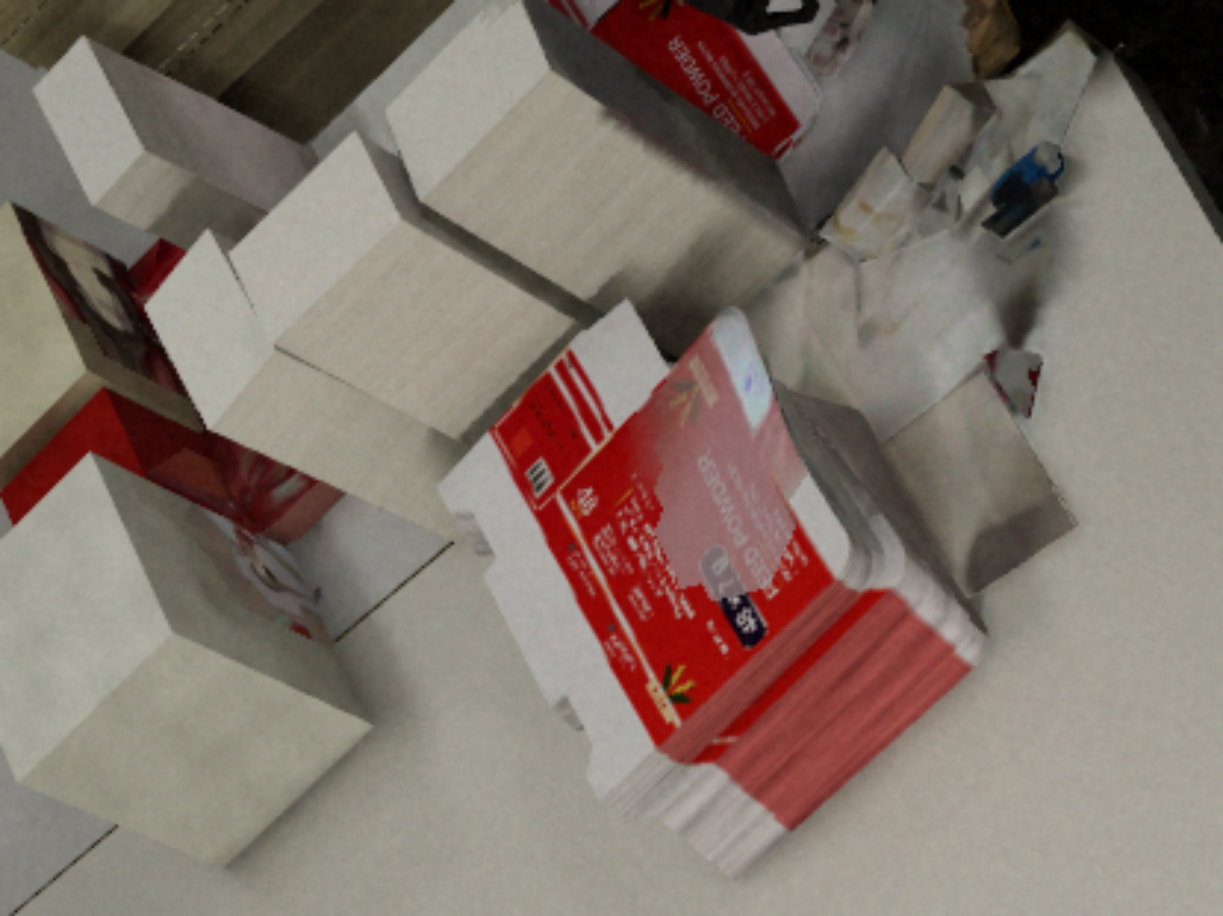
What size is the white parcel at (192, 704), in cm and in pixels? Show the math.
Physical size ≈ 30.2 cm
Endpoints: (14, 527), (291, 803)
Size in pixels = √((291 − 14)² + (803 − 527)²) = 391 px
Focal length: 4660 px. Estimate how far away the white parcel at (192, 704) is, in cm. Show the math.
Depth = focal length × physical size ÷ size in pixels = 4660 × 30.2 ÷ 391 = 359.9 cm
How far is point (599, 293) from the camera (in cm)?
342.6
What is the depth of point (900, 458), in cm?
334.5
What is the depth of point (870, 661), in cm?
323.8
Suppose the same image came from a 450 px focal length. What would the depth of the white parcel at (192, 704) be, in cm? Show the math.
Depth = focal length × physical size ÷ size in pixels = 450 × 30.2 ÷ 391 = 34.8 cm
